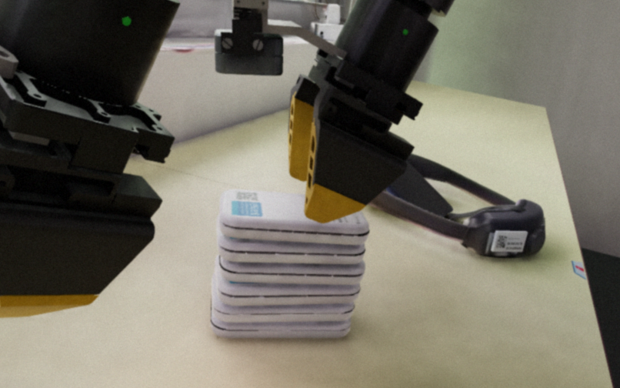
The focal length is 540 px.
Estimate depth: the spot at x=351, y=28. Use a full sentence.
Answer: The depth at the spot at x=351, y=28 is 0.347 m.
How far does the camera sit from the black headband rig located at x=499, y=229? Use a full sentence.
Answer: The black headband rig located at x=499, y=229 has a depth from the camera of 0.569 m.
Compute the norm of the vector from the black headband rig located at x=499, y=229 to the spot at x=258, y=337. Use a full sentence.
Answer: The spot at x=258, y=337 lies at a distance from the black headband rig located at x=499, y=229 of about 0.305 m.
